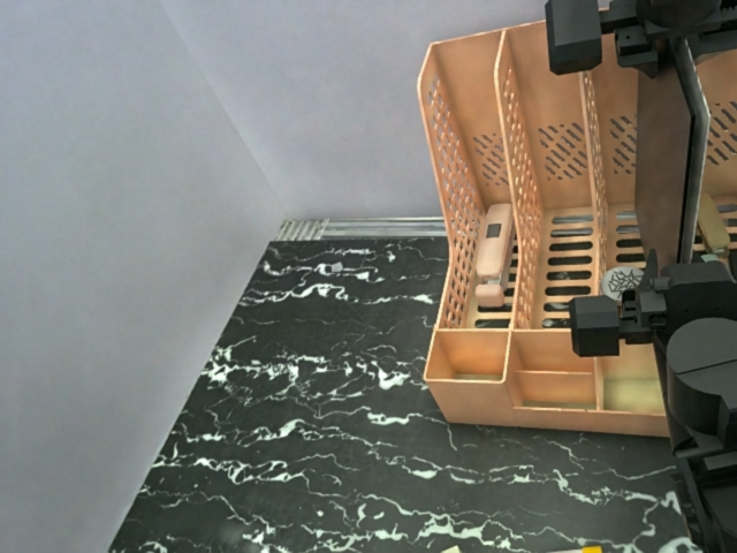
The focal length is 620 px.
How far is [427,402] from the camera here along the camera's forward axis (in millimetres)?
720

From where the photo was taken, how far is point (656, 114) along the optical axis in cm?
56.1

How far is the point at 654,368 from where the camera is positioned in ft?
2.040

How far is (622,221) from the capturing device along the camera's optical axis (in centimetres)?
78.8

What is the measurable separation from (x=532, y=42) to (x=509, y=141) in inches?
4.34

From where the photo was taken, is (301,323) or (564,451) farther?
(301,323)

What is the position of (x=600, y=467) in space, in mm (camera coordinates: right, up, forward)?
(225, -185, 605)

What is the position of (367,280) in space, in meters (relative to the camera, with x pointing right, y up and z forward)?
(-0.001, -0.006, 0.886)

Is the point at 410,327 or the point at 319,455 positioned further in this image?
the point at 410,327

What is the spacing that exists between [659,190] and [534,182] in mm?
224

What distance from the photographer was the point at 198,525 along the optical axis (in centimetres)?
71.9

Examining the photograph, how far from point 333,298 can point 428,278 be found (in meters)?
0.141

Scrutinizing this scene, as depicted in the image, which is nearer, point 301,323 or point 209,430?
point 209,430

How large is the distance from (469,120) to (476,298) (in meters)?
0.222

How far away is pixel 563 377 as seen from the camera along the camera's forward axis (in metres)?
0.618

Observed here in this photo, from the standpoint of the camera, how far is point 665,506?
56.3 centimetres

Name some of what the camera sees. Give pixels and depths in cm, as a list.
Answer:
- orange storage organizer (557,386): 63.5 cm

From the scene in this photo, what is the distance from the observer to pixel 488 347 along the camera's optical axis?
26.27 inches
